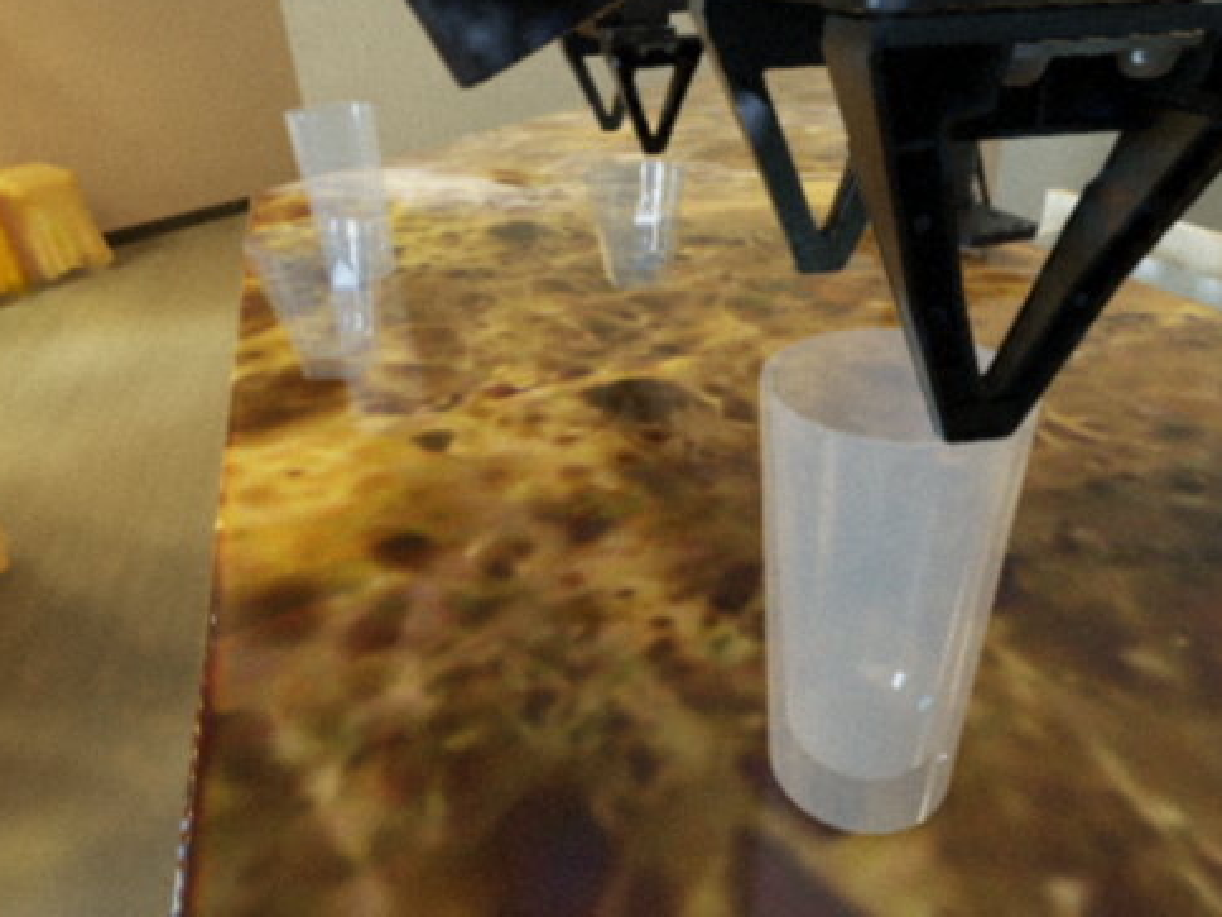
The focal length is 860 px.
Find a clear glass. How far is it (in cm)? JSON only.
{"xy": [634, 208], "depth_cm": 62.9}
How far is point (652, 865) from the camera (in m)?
0.245
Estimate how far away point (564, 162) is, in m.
1.117
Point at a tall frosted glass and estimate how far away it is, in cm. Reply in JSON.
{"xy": [920, 572], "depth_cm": 19.9}
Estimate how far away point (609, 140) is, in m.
1.249
